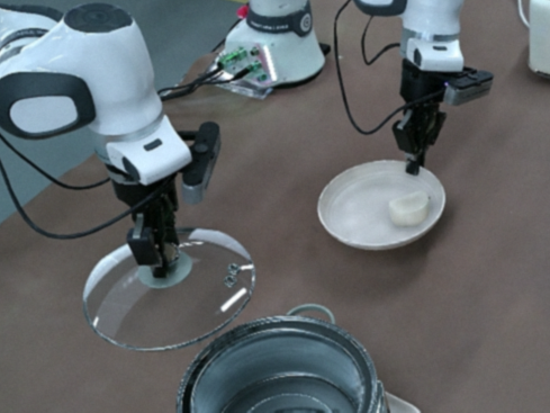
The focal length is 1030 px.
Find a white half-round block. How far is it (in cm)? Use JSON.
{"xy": [418, 203], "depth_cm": 156.1}
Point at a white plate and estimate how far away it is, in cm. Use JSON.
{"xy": [366, 187], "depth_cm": 165.9}
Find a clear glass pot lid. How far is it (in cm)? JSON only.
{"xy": [124, 298], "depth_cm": 130.2}
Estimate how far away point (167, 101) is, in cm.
205.1
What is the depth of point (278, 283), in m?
1.595
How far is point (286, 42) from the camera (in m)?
1.970
